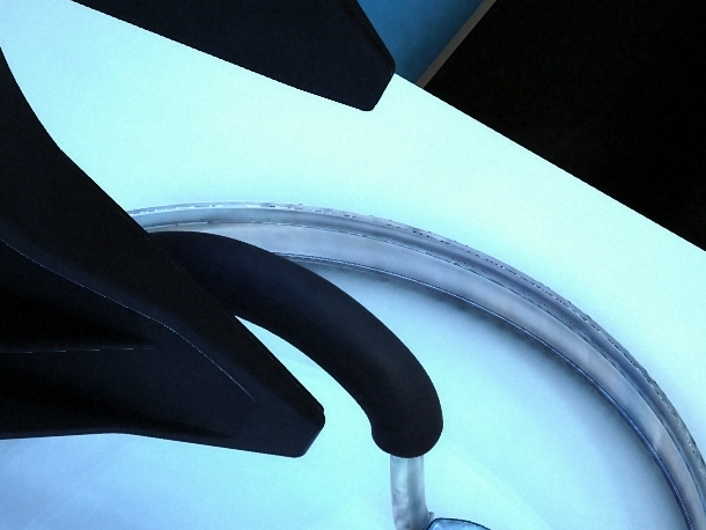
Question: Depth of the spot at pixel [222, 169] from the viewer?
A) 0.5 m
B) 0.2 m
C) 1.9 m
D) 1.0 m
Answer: A

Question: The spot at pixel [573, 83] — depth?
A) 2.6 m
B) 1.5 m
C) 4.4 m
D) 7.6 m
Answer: B

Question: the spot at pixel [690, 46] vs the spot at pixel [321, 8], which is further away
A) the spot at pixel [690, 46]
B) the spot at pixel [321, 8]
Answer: A

